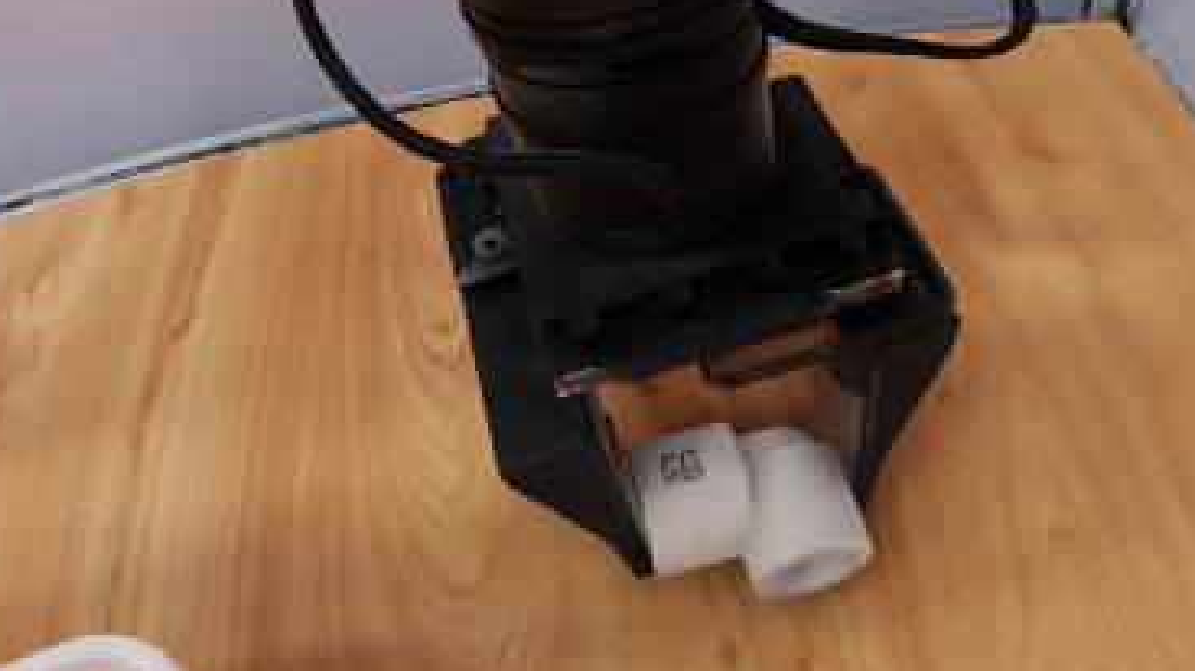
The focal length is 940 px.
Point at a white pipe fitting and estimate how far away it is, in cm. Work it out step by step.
Position in the image: (815, 513)
Edge pixels: (648, 538), (849, 484)
Span in the image = √((849 − 648)² + (538 − 484)²) = 208 px
Physical span ≈ 5.6 cm
Distance from the camera = focal length × physical span ÷ span in the image = 940 × 5.6 ÷ 208 = 25.3 cm
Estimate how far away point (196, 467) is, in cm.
32.4
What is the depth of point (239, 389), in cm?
34.2
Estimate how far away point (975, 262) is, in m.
0.310
